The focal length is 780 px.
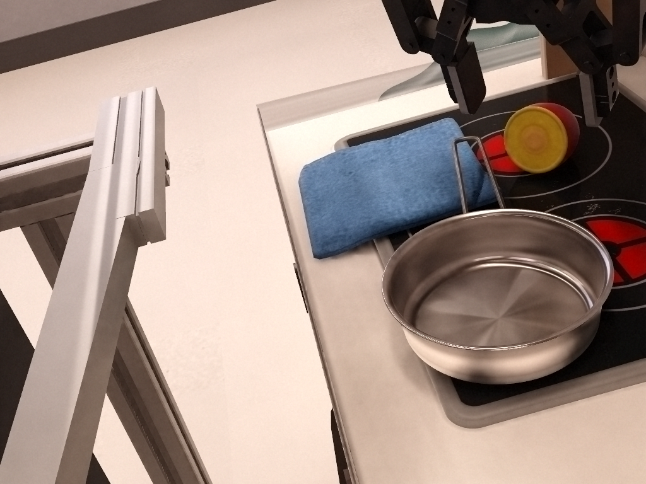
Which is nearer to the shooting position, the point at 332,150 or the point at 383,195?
the point at 383,195

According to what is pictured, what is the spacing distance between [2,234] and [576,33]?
1566 millimetres

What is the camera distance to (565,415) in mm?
314

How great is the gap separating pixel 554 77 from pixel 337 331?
0.288 m

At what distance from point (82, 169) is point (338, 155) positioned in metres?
0.176

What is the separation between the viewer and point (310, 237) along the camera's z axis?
0.452 metres

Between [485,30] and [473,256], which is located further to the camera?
[485,30]

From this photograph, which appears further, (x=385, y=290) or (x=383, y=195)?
(x=383, y=195)

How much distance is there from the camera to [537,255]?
1.255ft

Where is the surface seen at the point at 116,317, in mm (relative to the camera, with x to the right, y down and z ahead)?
(-95, 35, 356)

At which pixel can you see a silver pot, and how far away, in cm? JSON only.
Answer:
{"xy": [455, 273], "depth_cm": 39.2}

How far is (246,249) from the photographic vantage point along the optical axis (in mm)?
1446

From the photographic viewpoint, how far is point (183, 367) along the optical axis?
120.9 centimetres

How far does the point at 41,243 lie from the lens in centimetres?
55.8

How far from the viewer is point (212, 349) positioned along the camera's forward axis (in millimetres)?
1229

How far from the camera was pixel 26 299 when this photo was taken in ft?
4.800

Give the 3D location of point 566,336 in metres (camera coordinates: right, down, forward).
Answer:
(0.097, 0.038, 0.311)

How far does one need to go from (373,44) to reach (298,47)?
0.786 ft

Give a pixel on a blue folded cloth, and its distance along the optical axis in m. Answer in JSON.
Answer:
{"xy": [412, 181], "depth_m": 0.464}
